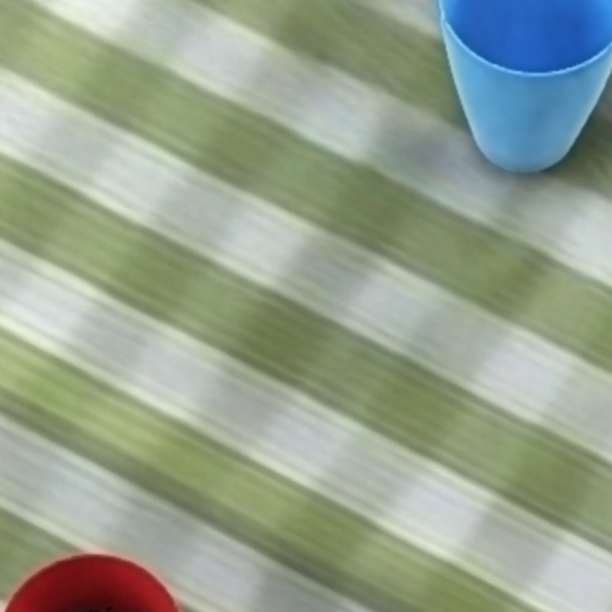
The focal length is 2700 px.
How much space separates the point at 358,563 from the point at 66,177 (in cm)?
21.1

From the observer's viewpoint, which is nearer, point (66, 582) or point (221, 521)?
point (66, 582)

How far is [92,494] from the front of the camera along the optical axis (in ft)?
3.506

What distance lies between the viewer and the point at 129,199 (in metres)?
1.124

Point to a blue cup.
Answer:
[512,27]

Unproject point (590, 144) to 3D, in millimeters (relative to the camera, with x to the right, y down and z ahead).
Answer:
(119, -67, 1127)

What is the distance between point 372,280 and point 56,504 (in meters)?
0.159

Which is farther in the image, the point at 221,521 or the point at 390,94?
the point at 390,94

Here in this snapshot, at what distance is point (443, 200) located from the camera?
1119 millimetres

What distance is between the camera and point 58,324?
110.1 centimetres

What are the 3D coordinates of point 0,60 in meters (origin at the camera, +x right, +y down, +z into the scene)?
(-0.131, -0.106, 1.154)

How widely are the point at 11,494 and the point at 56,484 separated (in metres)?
0.019

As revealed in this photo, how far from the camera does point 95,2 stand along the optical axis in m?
1.165

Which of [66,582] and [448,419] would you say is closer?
[66,582]

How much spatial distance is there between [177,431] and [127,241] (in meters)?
0.088

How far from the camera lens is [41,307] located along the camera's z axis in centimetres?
110.4

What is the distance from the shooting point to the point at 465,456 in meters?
1.071

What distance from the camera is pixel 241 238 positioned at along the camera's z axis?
1115mm
